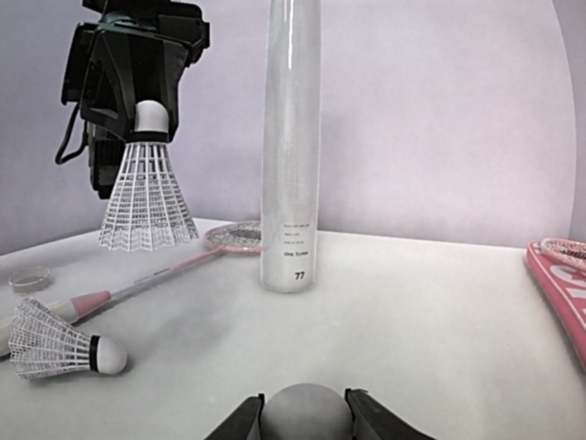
how far left right up down to get on the white shuttlecock seen at column 150, row 119
(in cm) Left: 7.9cm / up: 10.8cm.
Distance from the jaw tips to the white shuttlecock seen at column 150, row 119 along the approach axis in cm? Approximately 6.2cm.
Should you shift left or right to be lined up with the badminton racket seen at column 68, row 305? Left.
find the forward offset of the badminton racket seen at column 68, row 305 from the fingertips along the tool axis
(in cm) Approximately 10.6cm.
Which way, up or down in the wrist camera picture, should the jaws move so they point straight at the white shuttlecock tube seen at column 298, row 132? Up.
